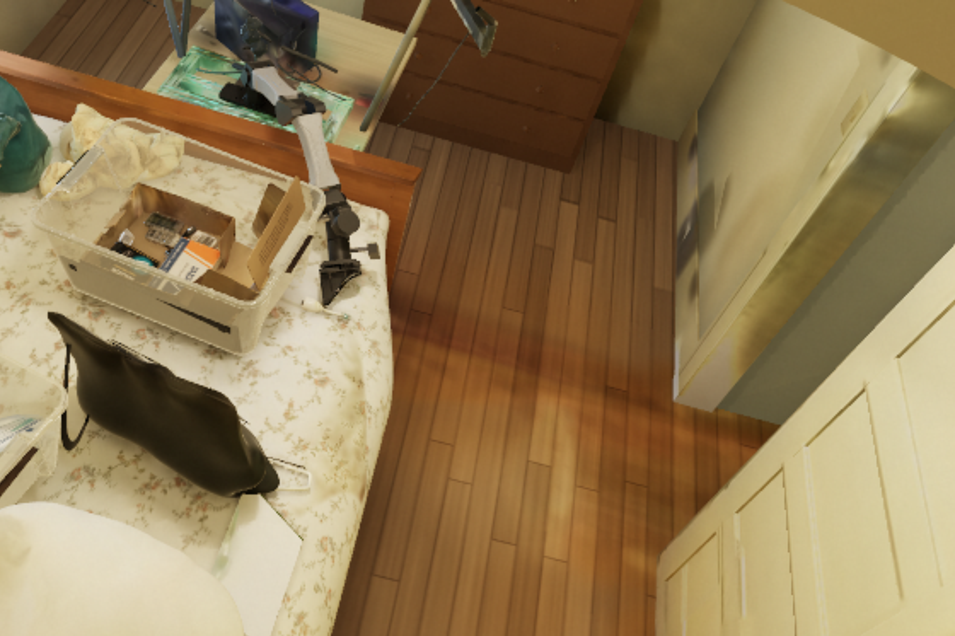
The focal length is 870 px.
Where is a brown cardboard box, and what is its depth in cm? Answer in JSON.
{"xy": [280, 208], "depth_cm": 189.5}
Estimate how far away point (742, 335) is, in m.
2.808
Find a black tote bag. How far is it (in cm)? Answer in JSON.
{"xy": [215, 459], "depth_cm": 168.6}
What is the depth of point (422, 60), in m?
3.474
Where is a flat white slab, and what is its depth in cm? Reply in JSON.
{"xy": [268, 551], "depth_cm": 176.5}
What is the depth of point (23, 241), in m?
2.125
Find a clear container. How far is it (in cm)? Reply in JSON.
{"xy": [188, 161], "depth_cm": 210.6}
